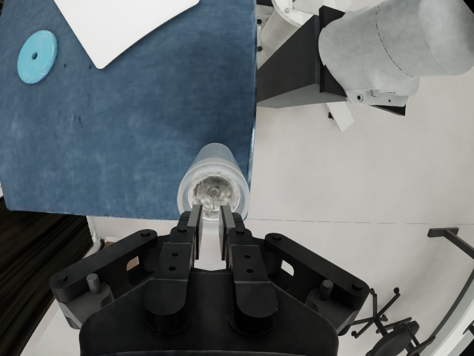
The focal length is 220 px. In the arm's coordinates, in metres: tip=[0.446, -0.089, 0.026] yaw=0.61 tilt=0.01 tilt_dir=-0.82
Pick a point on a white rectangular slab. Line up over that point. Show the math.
White rectangular slab: at (106, 12)
Spot straight below the gripper: (211, 193)
Offset right in the picture ≈ -0.188 m
Offset up in the picture ≈ 0.273 m
Picture right, in the arm's axes = (cos(yaw), sin(yaw)) = (cos(0.61), sin(0.61)) = (0.820, 0.573)
Picture up, in the arm's axes = (-sin(yaw), cos(yaw)) = (-0.573, 0.820)
Move = offset right × picture right + offset up × picture up = -0.188 × (0.820, 0.573) + 0.273 × (-0.573, 0.820) = (-0.311, 0.116) m
Goal = tip + move = (0.446, -0.089) + (-0.311, 0.116) = (0.135, 0.027) m
Length of the move = √((-0.311)² + 0.116²) = 0.332 m
Lined up before moving (within 0.02 m)? 0.332 ≥ 0.02, so no
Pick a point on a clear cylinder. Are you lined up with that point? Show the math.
Clear cylinder: at (208, 157)
Spot straight below the gripper: (211, 193)
Offset right in the picture ≈ -0.004 m
Offset up in the picture ≈ 0.031 m
Picture right, in the arm's axes = (cos(yaw), sin(yaw)) = (cos(0.61), sin(0.61)) = (0.820, 0.573)
Picture up, in the arm's axes = (-sin(yaw), cos(yaw)) = (-0.573, 0.820)
Move = offset right × picture right + offset up × picture up = -0.004 × (0.820, 0.573) + 0.031 × (-0.573, 0.820) = (-0.021, 0.023) m
Goal = tip + move = (0.446, -0.089) + (-0.021, 0.023) = (0.425, -0.066) m
Length of the move = √((-0.021)² + 0.023²) = 0.031 m
Lined up (within 0.02 m)? 0.031 ≥ 0.02, so no
